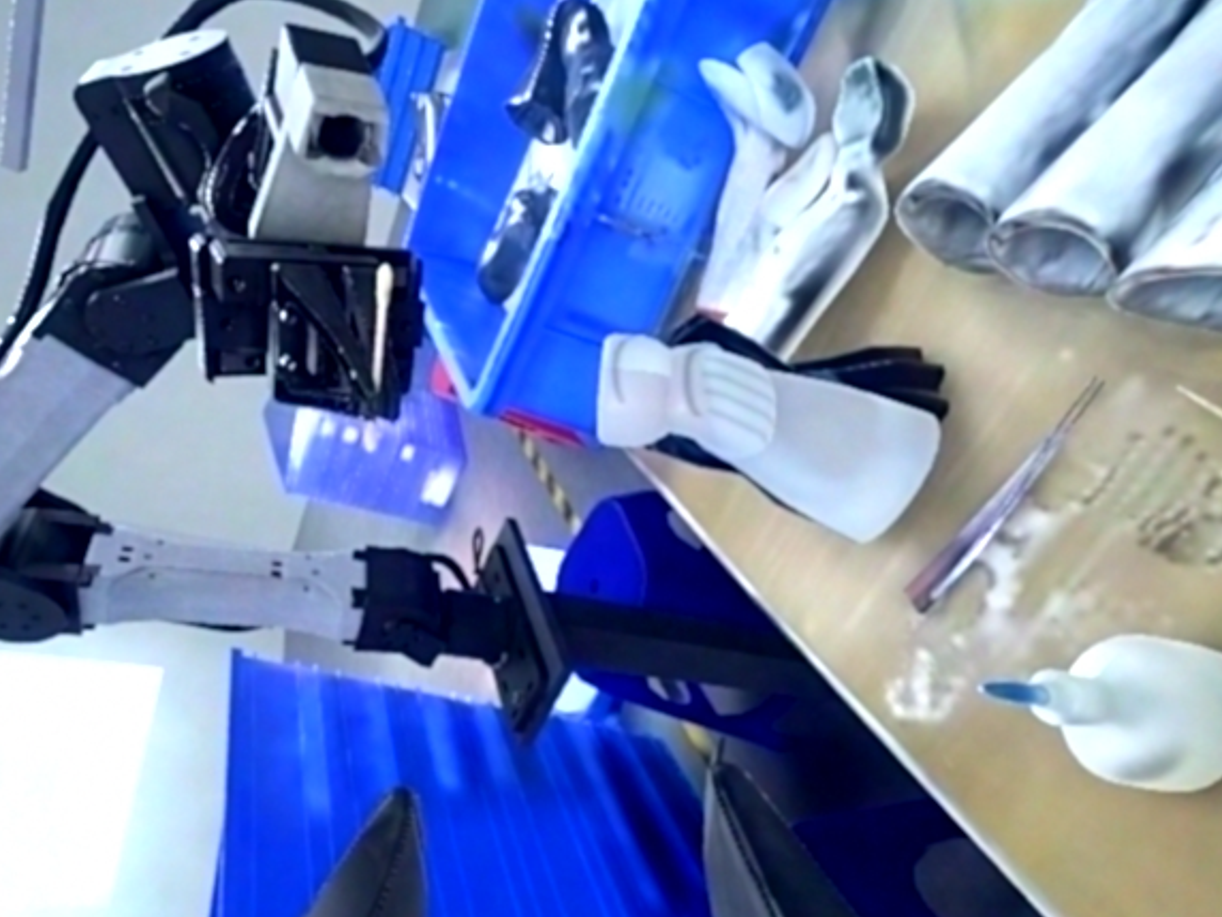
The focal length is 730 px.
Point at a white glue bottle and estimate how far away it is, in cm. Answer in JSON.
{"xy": [1186, 729], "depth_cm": 20.3}
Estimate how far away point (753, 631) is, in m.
0.829
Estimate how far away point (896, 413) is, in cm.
30.6
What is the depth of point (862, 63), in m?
0.377
